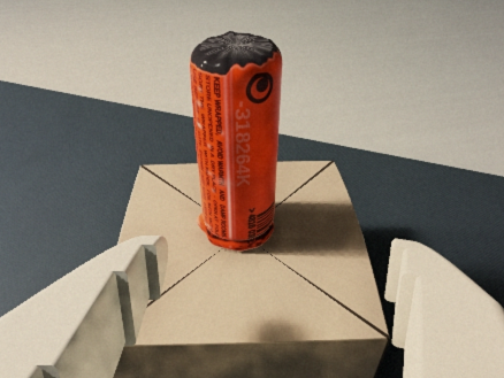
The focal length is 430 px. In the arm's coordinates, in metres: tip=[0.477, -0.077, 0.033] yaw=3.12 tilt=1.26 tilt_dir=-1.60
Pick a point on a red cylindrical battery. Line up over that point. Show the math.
Red cylindrical battery: at (237, 94)
Where the gripper would land: (250, 311)
Offset right in the image ≈ -0.003 m
Offset up in the image ≈ 0.019 m
Image right, in the arm's axes = (cos(yaw), sin(yaw)) = (cos(3.12), sin(3.12)) = (-1.000, 0.022)
Image up, in the arm's axes = (-sin(yaw), cos(yaw)) = (-0.022, -1.000)
Move = offset right · image right + offset up · image up = -0.003 · (-1.000, 0.022) + 0.019 · (-0.022, -1.000) = (0.003, -0.019) m
Target = tip + move = (0.477, -0.077) + (0.003, -0.019) = (0.480, -0.096) m
Distance to move = √(0.003² + (-0.019)²) = 0.019 m
Lined up already (within 0.02 m)? 0.019 < 0.02, so yes
